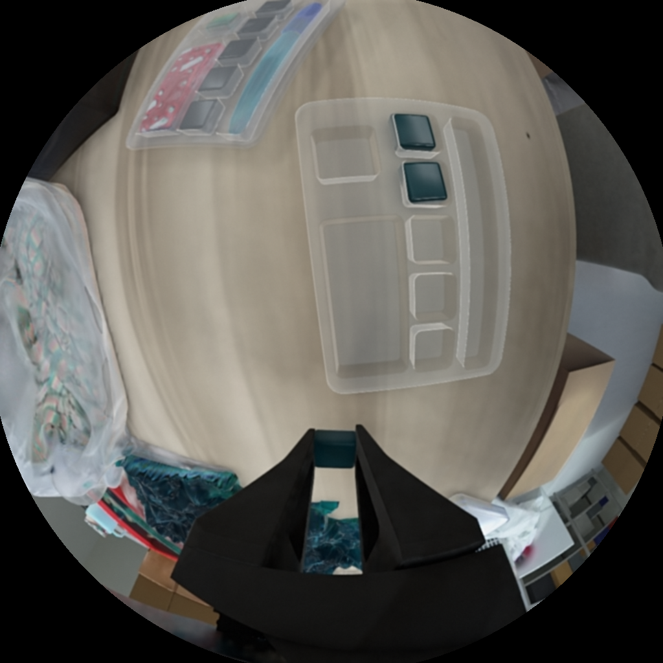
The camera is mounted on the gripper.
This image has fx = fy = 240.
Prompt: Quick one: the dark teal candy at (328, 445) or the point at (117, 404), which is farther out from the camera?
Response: Looks like the point at (117, 404).

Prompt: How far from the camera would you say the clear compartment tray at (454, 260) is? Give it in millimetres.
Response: I'd estimate 97 millimetres.

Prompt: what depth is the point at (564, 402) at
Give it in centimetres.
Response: About 54.5 centimetres from the camera.

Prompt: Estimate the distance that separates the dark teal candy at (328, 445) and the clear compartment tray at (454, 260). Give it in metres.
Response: Around 0.103 metres, point to point.

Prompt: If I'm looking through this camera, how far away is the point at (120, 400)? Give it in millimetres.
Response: Roughly 140 millimetres from the viewpoint.

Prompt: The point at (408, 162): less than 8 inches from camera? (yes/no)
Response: Yes.

